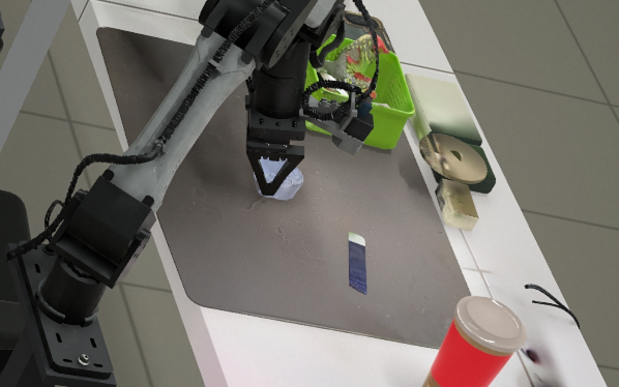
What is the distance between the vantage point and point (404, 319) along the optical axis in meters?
3.55

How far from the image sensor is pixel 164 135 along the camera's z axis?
125.82 inches

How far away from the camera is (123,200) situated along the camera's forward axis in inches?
125.62

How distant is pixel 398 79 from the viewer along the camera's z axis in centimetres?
385.6

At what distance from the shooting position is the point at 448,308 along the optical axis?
3.60 meters

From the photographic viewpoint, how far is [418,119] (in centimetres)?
388.5

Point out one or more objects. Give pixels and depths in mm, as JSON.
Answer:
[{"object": "dark blue strip", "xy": [355, 247], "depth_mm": 3620}]

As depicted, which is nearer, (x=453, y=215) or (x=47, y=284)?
(x=47, y=284)

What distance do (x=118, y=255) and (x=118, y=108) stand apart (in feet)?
1.59

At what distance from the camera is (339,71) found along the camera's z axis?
3851 millimetres

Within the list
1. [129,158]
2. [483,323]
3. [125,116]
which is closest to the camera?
[129,158]

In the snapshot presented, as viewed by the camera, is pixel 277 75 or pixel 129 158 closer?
pixel 129 158

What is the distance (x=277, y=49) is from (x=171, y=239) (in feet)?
1.11

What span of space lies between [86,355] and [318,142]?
2.217ft

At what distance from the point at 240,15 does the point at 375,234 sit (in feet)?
1.71

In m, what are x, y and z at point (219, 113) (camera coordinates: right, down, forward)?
(-0.109, -0.097, 3.730)

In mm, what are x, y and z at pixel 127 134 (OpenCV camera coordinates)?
(-213, -70, 3607)

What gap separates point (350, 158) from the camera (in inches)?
148.62
